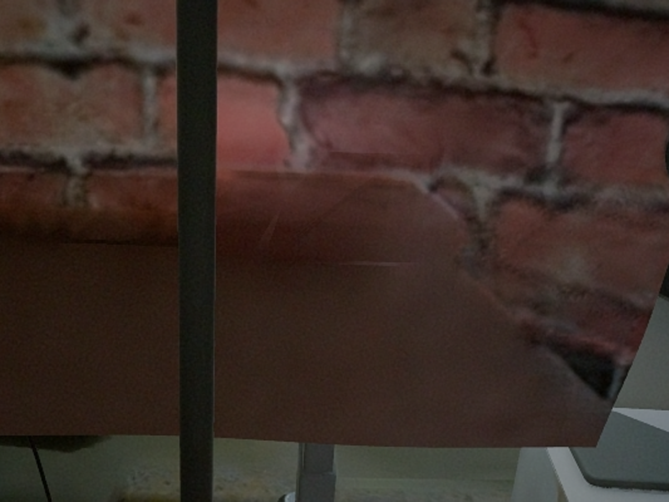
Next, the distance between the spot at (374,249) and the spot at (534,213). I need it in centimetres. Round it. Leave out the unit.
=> 13
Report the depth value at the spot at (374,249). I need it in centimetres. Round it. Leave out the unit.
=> 62
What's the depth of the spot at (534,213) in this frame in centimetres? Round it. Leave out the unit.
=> 63
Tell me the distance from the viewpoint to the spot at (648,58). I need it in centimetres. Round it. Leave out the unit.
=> 60
